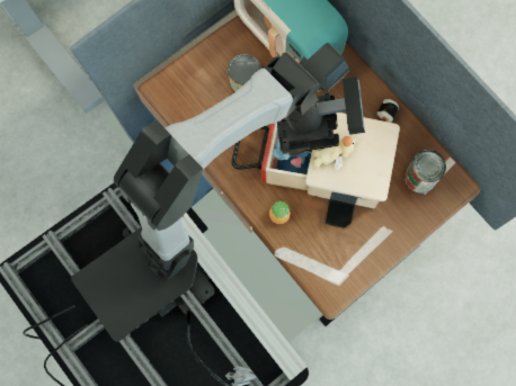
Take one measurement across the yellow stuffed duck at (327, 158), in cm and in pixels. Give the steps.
Physical span: about 7.8 cm
Endpoints: (314, 166), (353, 146)
Apparent span = sqrt((353 - 314)^2 + (166 - 146)^2) = 44 px
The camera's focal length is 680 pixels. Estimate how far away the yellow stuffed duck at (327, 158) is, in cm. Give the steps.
Depth = focal length * physical span / apparent span = 680 * 7.8 / 44 = 120.5 cm
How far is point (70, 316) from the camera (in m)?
1.24
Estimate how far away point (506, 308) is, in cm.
192.1
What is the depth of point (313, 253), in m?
1.27
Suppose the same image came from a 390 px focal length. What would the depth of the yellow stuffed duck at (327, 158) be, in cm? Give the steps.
Depth = focal length * physical span / apparent span = 390 * 7.8 / 44 = 69.1 cm
